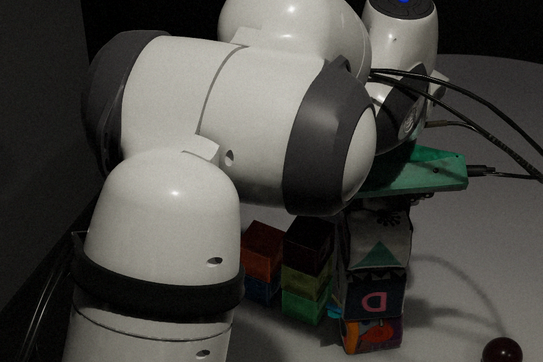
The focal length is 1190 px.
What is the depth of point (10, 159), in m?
2.416
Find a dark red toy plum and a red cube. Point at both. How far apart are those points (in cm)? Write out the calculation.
Dark red toy plum: pixel (506, 354), depth ≈ 157.7 cm
Red cube: pixel (306, 254), depth ≈ 157.4 cm
Difference across the image ≈ 29.7 cm
Depth difference = 157.7 - 157.4 = 0.3 cm
Straight-line distance = sqrt(difference across the image^2 + depth difference^2) = sqrt(29.7^2 + 0.3^2) = 29.7 cm
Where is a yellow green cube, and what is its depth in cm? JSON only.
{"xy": [301, 283], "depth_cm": 161.5}
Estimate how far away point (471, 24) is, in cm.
226.5
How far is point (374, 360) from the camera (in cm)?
162.5
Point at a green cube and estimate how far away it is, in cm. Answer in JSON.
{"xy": [291, 307], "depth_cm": 166.5}
